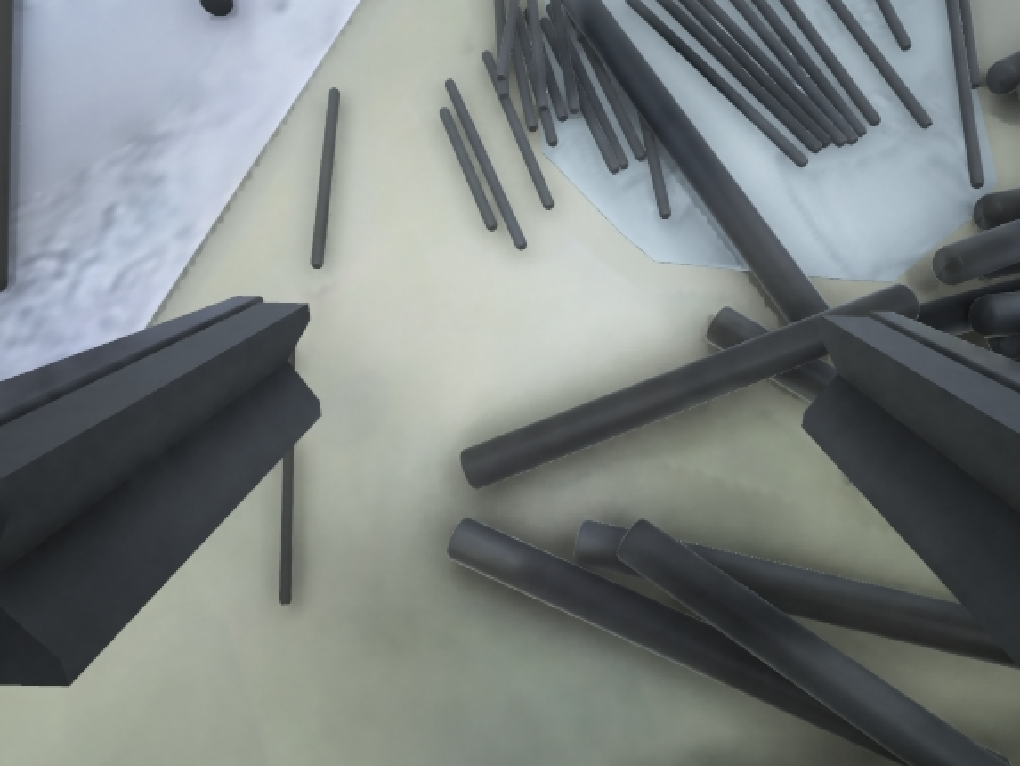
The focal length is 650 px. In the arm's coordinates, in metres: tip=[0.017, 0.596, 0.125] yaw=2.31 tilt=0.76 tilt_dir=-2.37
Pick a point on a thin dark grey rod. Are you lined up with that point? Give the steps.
Thin dark grey rod: at (330, 138)
Spot straight below the gripper: (563, 423)
Offset right in the image ≈ -0.078 m
Offset up in the image ≈ 0.102 m
Image right, in the arm's axes = (cos(yaw), sin(yaw)) = (cos(2.31), sin(2.31)) = (-0.674, 0.739)
Image up, in the arm's axes = (-sin(yaw), cos(yaw)) = (-0.739, -0.674)
Move = offset right · image right + offset up · image up = -0.078 · (-0.674, 0.739) + 0.102 · (-0.739, -0.674) = (-0.023, -0.126) m
Target = tip + move = (0.017, 0.596) + (-0.023, -0.126) = (-0.006, 0.470) m
Distance to move = √((-0.023)² + (-0.126)²) = 0.128 m
Lined up (within 0.02 m)? 0.128 ≥ 0.02, so no
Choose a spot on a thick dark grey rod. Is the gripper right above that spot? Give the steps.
Thick dark grey rod: at (709, 187)
Spot straight below the gripper: (563, 423)
Offset right in the image ≈ 0.042 m
Offset up in the image ≈ 0.077 m
Image right, in the arm's axes = (cos(yaw), sin(yaw)) = (cos(2.31), sin(2.31)) = (-0.674, 0.739)
Image up, in the arm's axes = (-sin(yaw), cos(yaw)) = (-0.739, -0.674)
Move = offset right · image right + offset up · image up = 0.042 · (-0.674, 0.739) + 0.077 · (-0.739, -0.674) = (-0.085, -0.021) m
Target = tip + move = (0.017, 0.596) + (-0.085, -0.021) = (-0.068, 0.575) m
Distance to move = √((-0.085)² + (-0.021)²) = 0.088 m
Lined up (within 0.02 m)? 0.088 ≥ 0.02, so no
